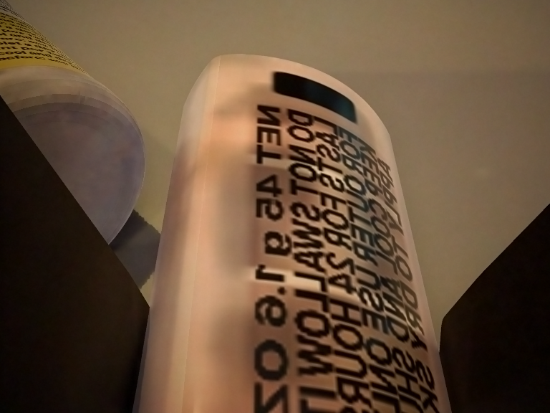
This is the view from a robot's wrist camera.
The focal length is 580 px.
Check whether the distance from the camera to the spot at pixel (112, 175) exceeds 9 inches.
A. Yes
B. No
B. No
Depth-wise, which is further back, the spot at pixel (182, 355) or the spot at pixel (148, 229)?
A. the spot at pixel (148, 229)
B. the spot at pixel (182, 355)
A. the spot at pixel (148, 229)
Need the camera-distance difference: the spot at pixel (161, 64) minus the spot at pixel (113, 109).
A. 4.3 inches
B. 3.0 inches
B. 3.0 inches
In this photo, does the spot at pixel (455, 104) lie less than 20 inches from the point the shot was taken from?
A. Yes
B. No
A. Yes
